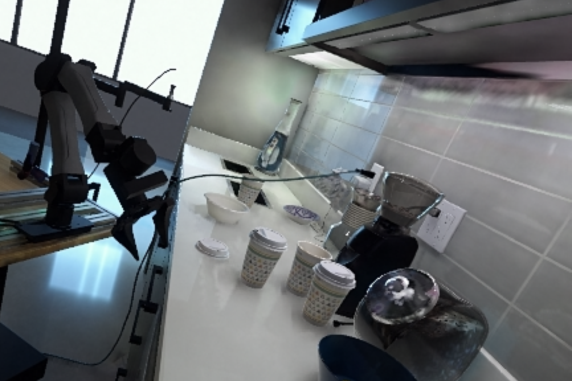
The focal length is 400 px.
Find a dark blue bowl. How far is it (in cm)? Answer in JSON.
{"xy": [360, 353], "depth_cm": 71.5}
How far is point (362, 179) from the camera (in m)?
1.374
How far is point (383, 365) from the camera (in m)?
0.701
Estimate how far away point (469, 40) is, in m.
0.850
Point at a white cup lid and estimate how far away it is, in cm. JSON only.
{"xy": [221, 250], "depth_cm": 100.7}
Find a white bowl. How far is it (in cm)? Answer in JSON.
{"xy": [225, 214], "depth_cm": 124.1}
